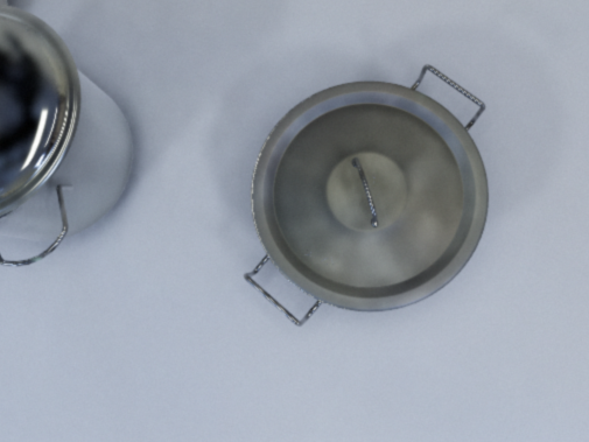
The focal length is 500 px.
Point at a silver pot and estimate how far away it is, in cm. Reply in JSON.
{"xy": [97, 187], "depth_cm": 23.5}
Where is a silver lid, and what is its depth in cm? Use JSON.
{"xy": [408, 195], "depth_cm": 20.9}
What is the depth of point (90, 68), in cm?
27.9
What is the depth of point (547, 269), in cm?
23.6
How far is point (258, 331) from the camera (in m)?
0.24
